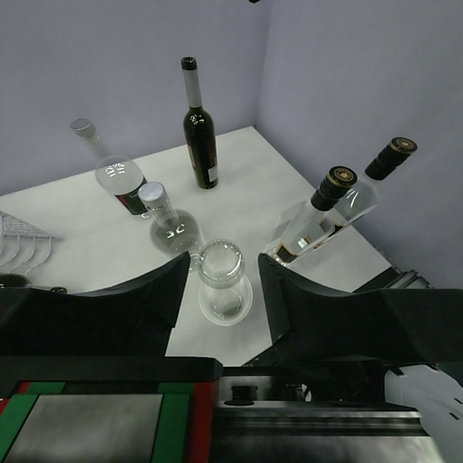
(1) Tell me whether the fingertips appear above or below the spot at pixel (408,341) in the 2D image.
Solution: The fingertips appear above the spot at pixel (408,341) in the 2D image.
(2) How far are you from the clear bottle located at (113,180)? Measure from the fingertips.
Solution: I estimate 33.4 cm.
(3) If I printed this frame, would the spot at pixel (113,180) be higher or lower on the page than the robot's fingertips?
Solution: The spot at pixel (113,180) is higher in the frame.
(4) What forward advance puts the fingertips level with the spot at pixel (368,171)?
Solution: 13.5 cm ahead.
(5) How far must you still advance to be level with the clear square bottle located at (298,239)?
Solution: Around 6.3 cm forward.
